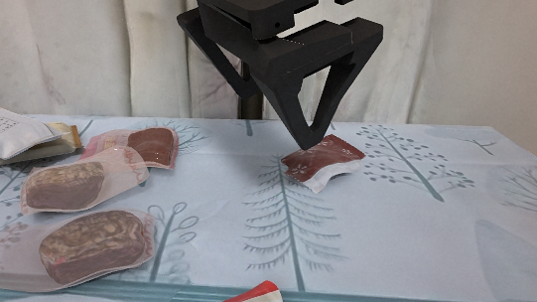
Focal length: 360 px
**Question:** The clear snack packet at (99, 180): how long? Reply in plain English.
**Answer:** About 0.087 m.

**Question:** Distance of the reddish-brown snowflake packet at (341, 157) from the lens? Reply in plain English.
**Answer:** Depth: 0.315 m.

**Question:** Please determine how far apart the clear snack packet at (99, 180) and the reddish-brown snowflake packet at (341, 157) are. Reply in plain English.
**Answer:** Straight line: 0.203 m.

